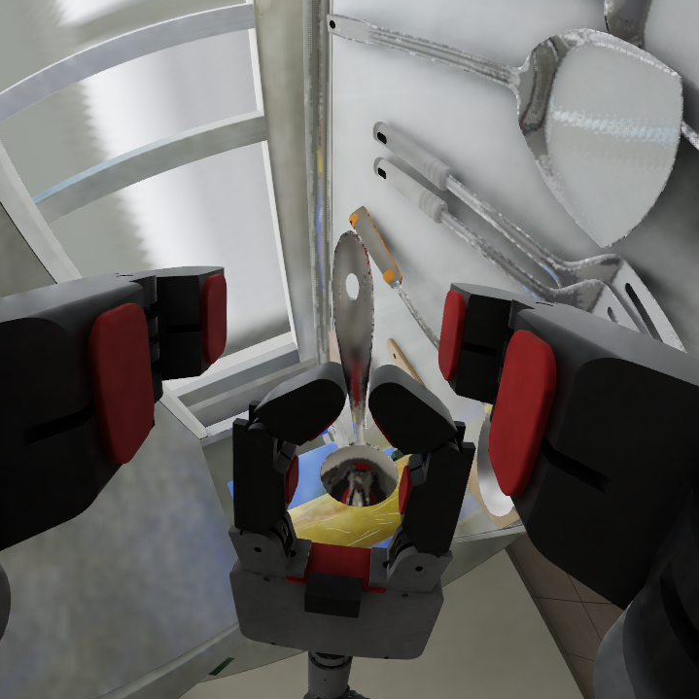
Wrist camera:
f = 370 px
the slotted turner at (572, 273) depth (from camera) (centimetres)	18.3
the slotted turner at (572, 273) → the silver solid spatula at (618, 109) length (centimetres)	9.9
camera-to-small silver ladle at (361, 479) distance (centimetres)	33.0
